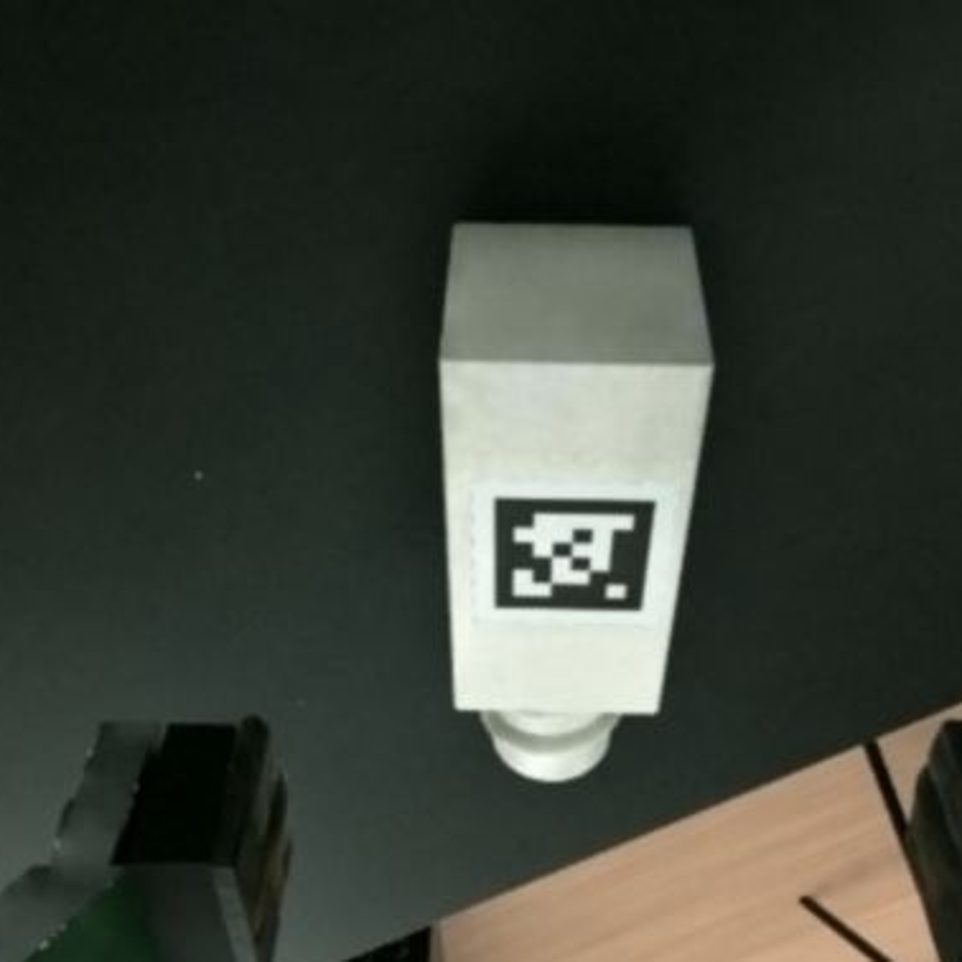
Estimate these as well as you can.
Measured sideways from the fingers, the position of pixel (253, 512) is 49 millimetres left.
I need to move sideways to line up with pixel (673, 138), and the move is 11 millimetres right.
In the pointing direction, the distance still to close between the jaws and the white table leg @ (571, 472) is 42 millimetres.
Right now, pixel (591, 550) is 44 millimetres from the gripper tips.
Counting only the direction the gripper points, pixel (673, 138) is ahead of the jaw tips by 69 millimetres.
